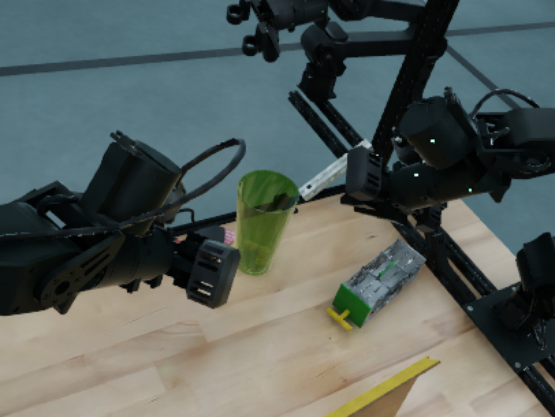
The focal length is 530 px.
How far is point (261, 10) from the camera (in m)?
0.962
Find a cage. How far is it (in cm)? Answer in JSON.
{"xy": [399, 275], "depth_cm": 89.4}
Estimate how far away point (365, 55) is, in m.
1.086
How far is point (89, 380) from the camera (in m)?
0.683
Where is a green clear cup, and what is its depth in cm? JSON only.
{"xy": [259, 198], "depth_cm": 80.2}
